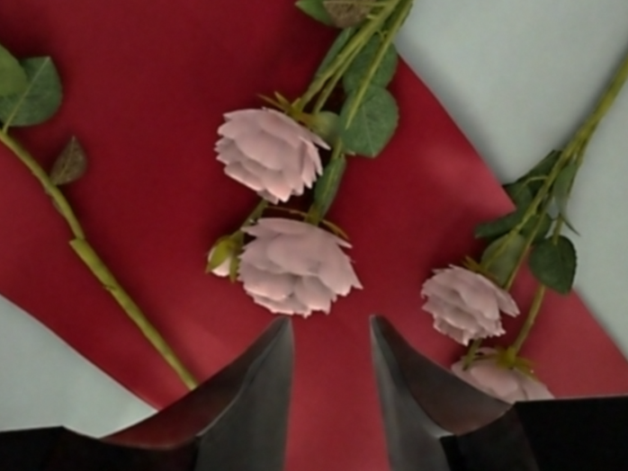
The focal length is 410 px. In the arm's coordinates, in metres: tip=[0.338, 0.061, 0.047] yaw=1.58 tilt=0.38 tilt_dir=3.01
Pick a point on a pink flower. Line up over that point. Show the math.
Pink flower: pixel (275, 142)
Spot straight below the gripper: (318, 218)
Offset right in the image: about -0.017 m
Offset up in the image: about 0.049 m
Image right, in the arm's axes = (cos(yaw), sin(yaw)) = (cos(1.58), sin(1.58)) = (-0.009, 1.000)
Image up, in the arm's axes = (-sin(yaw), cos(yaw)) = (-1.000, -0.009)
Move = offset right * image right + offset up * image up = -0.017 * (-0.009, 1.000) + 0.049 * (-1.000, -0.009) = (-0.049, -0.017) m
Goal = tip + move = (0.338, 0.061) + (-0.049, -0.017) = (0.289, 0.044) m
Length of the move = sqrt((-0.049)^2 + (-0.017)^2) = 0.052 m
Lined up before moving (within 0.02 m)? 0.052 >= 0.02, so no
